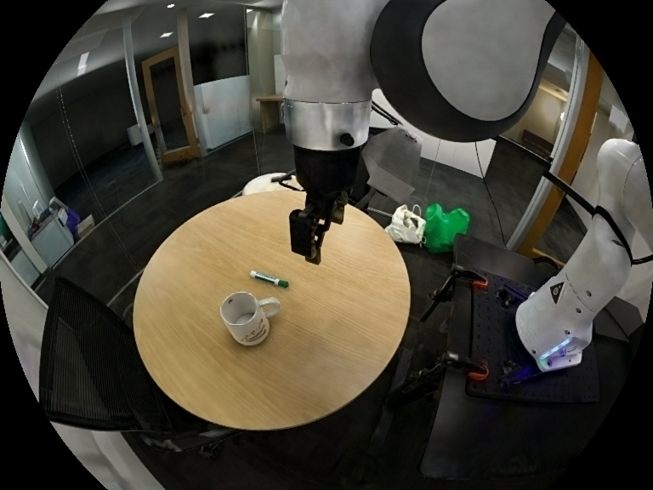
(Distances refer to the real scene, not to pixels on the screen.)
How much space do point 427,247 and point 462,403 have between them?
1662 mm

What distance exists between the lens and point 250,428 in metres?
0.344

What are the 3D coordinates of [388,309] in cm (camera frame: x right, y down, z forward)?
(16.6, 17.1, 57.0)

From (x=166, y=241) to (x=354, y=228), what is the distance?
2.458 ft

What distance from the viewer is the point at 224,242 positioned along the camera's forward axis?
747mm

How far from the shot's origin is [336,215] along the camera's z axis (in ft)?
1.198

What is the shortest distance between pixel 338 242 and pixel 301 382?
46.0 centimetres

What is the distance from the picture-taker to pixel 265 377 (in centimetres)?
43.4

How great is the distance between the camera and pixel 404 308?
1.870ft

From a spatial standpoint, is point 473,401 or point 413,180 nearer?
point 413,180

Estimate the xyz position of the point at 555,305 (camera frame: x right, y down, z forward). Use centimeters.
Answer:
(37.4, 9.9, 22.3)

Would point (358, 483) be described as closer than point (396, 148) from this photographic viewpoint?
No

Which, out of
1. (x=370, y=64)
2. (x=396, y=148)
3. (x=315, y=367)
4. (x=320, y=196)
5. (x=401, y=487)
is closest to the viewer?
(x=370, y=64)

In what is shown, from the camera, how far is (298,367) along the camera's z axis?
45.5cm

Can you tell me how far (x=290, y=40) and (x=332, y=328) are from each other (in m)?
0.549

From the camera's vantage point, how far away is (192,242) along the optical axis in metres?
0.749

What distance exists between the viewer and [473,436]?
0.700 ft
